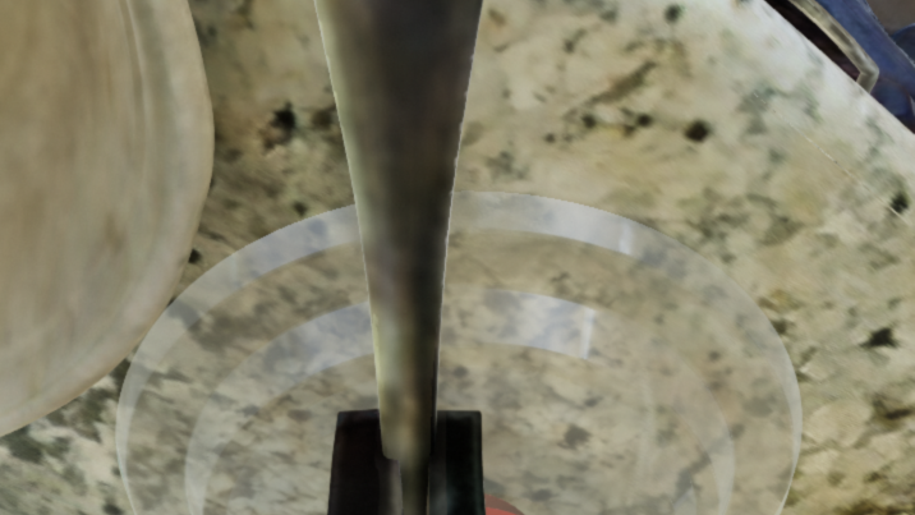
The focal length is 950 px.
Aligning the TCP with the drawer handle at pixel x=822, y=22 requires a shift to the right.
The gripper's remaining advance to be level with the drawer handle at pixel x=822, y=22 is 242 mm.
